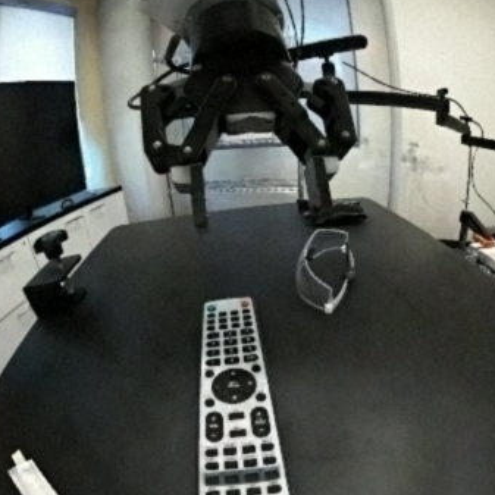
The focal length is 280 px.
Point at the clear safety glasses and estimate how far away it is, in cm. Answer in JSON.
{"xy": [326, 237], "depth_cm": 36.3}
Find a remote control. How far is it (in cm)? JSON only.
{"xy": [229, 489], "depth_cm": 10.7}
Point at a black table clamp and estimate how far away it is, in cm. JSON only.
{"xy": [47, 244], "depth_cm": 27.0}
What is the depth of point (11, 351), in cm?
107.5
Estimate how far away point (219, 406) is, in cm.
15.8
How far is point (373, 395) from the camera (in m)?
0.17
